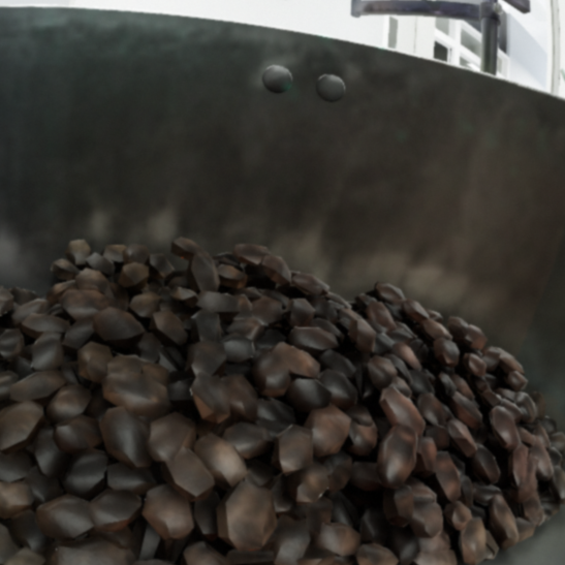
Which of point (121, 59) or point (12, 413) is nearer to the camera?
point (12, 413)

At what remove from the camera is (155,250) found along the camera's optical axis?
10.1 centimetres

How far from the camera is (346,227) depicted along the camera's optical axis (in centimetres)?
11.2

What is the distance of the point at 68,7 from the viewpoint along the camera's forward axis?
0.189 feet

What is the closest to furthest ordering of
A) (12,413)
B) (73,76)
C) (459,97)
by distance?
(12,413)
(73,76)
(459,97)

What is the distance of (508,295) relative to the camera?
99mm

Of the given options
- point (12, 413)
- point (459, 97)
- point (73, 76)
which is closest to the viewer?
point (12, 413)

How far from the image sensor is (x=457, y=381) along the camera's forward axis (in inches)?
3.22

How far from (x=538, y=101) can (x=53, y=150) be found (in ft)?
0.481

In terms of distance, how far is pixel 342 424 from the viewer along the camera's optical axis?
63 mm

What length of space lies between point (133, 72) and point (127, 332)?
2.85 inches

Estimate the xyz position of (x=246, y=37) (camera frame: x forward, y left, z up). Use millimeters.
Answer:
(85, 8, 75)

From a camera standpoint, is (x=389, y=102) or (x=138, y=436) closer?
(x=138, y=436)

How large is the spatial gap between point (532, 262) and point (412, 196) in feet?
0.154

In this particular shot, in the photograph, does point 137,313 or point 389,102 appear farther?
point 389,102

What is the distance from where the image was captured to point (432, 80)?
0.090m

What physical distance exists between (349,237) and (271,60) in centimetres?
6.3

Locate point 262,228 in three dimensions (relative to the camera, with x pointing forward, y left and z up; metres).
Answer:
(0.110, 0.006, 0.018)

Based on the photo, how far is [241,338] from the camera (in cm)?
7.1

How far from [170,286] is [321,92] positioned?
2.94 inches

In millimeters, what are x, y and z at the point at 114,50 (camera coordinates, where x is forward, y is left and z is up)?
(71, 44, 66)

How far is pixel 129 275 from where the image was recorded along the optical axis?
0.252 feet
